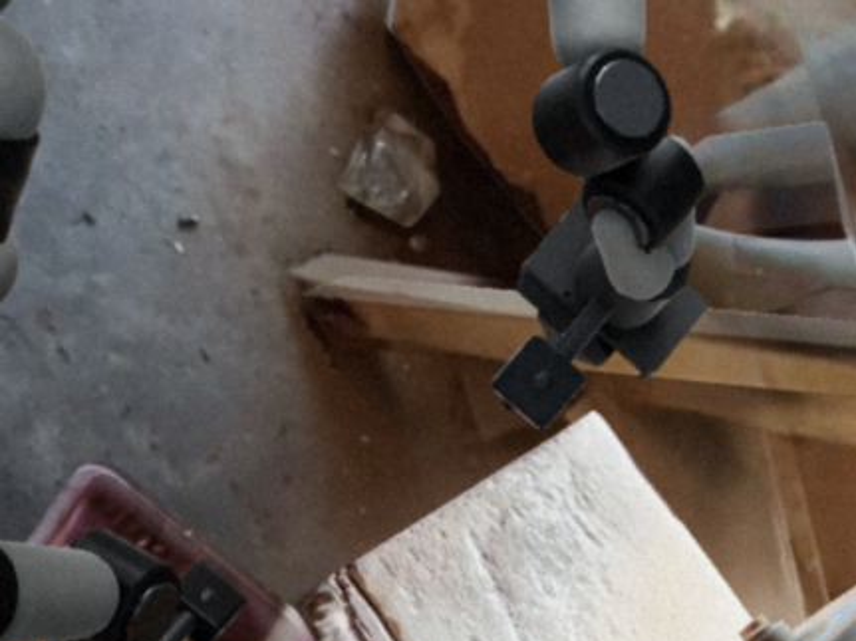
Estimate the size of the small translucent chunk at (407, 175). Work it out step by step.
Physical span ≈ 6.7 cm
Endpoints: (365, 151), (438, 192)
Apparent span = sqrt((438 - 365)^2 + (192 - 151)^2) = 84 px
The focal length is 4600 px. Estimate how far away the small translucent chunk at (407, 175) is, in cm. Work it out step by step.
Distance = focal length * physical span / apparent span = 4600 * 6.7 / 84 = 366.9 cm
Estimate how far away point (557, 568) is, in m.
2.812
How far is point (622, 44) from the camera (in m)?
2.640
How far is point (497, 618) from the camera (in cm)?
276.9
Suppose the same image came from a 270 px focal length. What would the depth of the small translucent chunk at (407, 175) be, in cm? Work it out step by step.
Distance = focal length * physical span / apparent span = 270 * 6.7 / 84 = 21.5 cm
